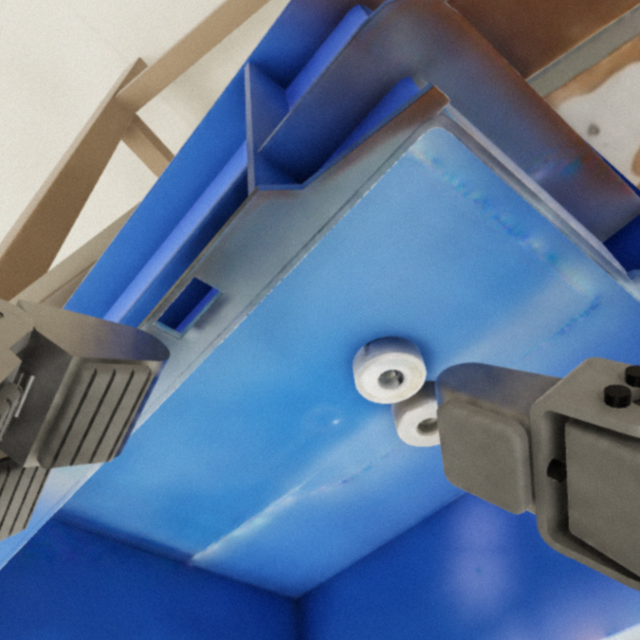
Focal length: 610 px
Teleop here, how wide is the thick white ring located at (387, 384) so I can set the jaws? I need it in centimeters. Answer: ~3.7 centimeters
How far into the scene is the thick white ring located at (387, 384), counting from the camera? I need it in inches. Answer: ~12.8 inches
